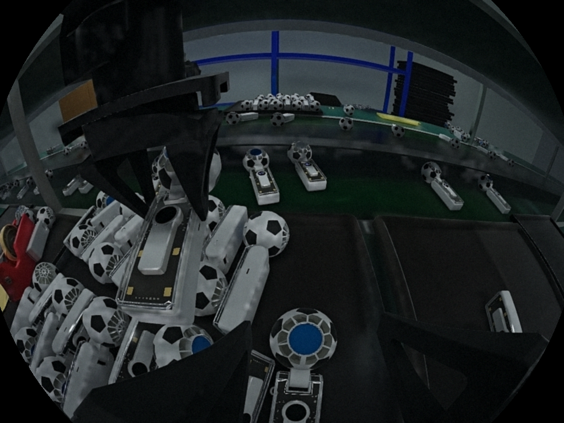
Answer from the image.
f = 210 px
how much do i slide the jaws over and up or down so they're lined up on pixel 131,364 Left: 162 millimeters / down: 94 millimeters
How much should the claw move across and up or down to aim at pixel 355,341? Right: 66 millimeters / down: 104 millimeters
Is the white soccer ball gadget located at 242,292 less than 90 millimeters away from the gripper tips or not? Reply YES or NO. NO
Left or right: which way must the jaws travel to line up with pixel 465,328? Right
How far must I push the gripper forward so the fingertips line up with pixel 465,328? About 70 millimeters
Work out whether, in its camera frame, the gripper shifts up or down to point straight at pixel 465,328. Down
How far ahead of your fingertips is pixel 355,341, counting only the way the gripper faces? About 91 millimeters
